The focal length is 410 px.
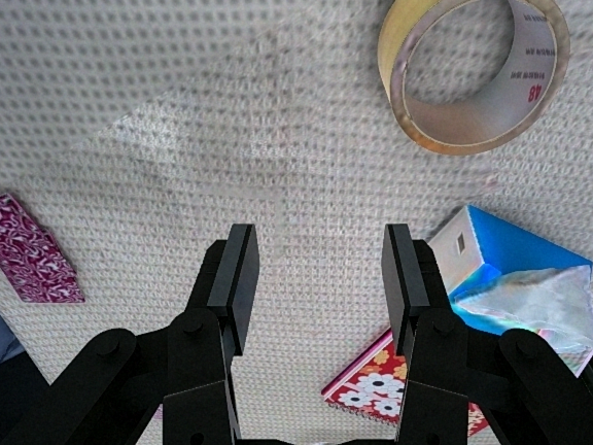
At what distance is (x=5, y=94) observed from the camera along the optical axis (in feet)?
0.90

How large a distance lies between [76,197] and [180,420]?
0.938ft

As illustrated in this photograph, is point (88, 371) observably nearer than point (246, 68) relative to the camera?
Yes

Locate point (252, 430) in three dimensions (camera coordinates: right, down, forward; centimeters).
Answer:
(-5.6, 26.9, 54.0)

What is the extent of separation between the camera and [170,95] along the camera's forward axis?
267 millimetres

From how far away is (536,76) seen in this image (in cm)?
20.7

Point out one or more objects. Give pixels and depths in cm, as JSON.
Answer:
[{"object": "pink patterned card", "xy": [29, 259], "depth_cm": 35.5}, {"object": "yellow tape roll", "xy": [489, 128], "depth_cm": 22.5}]

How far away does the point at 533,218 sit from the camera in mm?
310

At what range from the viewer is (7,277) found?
1.228 feet

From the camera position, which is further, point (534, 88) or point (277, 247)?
point (277, 247)

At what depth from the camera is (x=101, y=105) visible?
27.4 cm

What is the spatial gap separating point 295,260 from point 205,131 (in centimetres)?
13.0

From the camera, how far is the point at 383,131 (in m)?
0.27

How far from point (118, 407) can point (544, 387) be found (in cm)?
9.8

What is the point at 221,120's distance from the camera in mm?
275

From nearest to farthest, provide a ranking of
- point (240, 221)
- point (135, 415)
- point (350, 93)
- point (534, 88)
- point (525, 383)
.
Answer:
1. point (525, 383)
2. point (135, 415)
3. point (534, 88)
4. point (350, 93)
5. point (240, 221)

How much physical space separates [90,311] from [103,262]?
0.07m

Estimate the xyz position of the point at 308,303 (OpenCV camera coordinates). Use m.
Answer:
(0.012, 0.075, 0.383)
